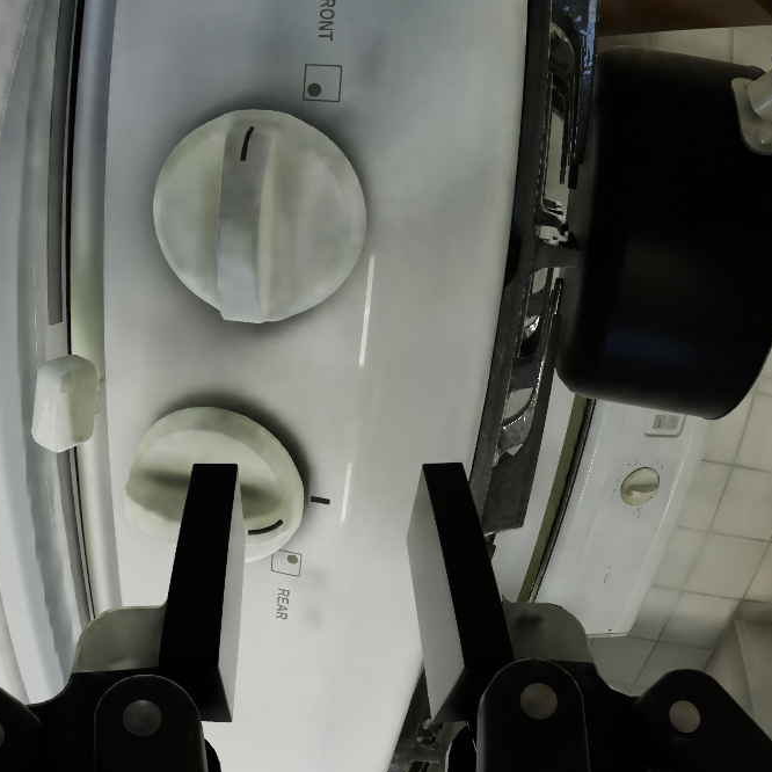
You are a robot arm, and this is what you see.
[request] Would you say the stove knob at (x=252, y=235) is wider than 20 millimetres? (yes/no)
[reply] yes
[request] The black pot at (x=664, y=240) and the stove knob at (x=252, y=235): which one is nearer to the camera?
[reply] stove knob
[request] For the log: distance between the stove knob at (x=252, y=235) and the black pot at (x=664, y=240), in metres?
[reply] 0.157
